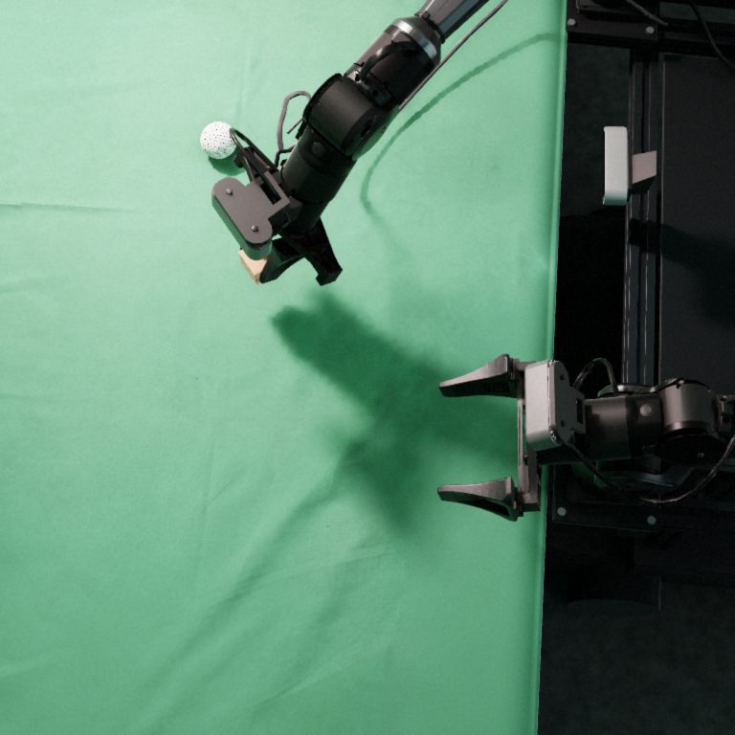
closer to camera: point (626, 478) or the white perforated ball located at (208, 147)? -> Point (626, 478) is the nearer one.
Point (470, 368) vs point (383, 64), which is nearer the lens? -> Point (383, 64), by the look of it.
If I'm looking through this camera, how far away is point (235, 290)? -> Approximately 1.44 meters.
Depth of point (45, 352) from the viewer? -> Estimated at 1.41 meters.
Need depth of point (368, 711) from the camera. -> That's 1.30 meters.
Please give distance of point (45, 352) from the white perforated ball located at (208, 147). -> It's about 0.28 meters.
